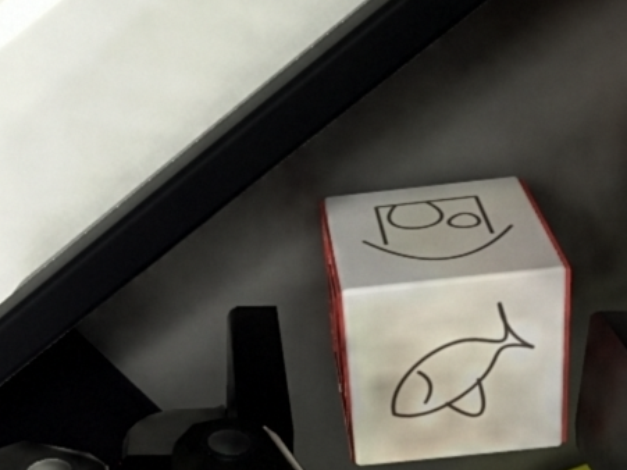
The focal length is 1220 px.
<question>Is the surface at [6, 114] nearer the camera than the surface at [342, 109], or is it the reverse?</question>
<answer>surface at [342, 109]</answer>
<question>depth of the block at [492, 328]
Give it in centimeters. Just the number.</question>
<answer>16.3</answer>
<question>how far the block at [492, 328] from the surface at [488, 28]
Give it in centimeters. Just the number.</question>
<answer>4.3</answer>
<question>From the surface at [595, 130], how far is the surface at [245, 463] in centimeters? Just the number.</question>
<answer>8.7</answer>
